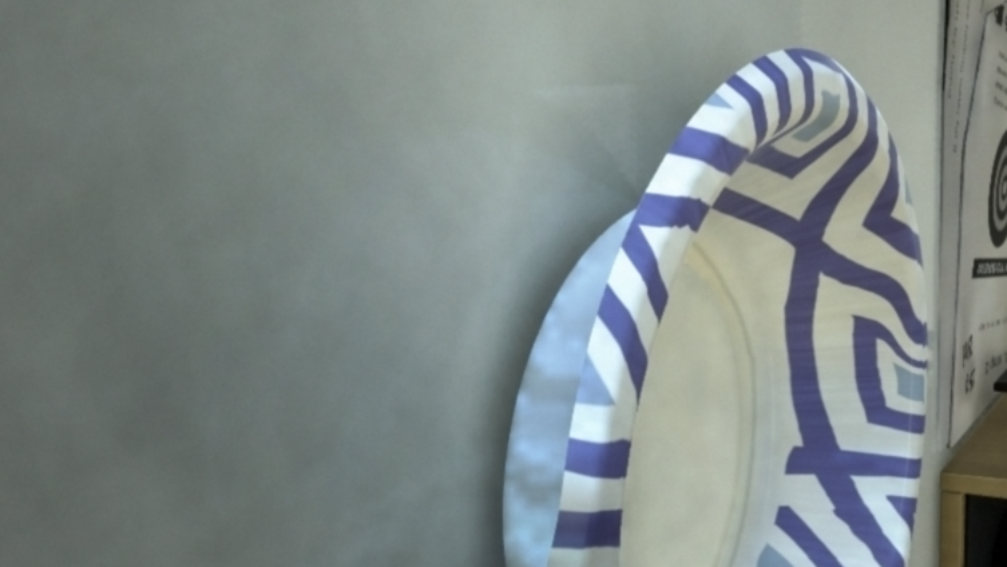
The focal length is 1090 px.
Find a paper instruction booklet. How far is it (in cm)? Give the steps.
Position in the image: (972, 365)
Endpoints: (983, 410), (1003, 2)
Size in pixels = √((1003 − 983)² + (410 − 2)²) = 408 px
True size ≈ 15.5 cm
Distance from the camera = focal length × true size / size in pixels = 1090 × 15.5 / 408 = 41.4 cm
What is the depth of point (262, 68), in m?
0.13
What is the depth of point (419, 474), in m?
0.16
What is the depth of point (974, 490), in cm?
40.0
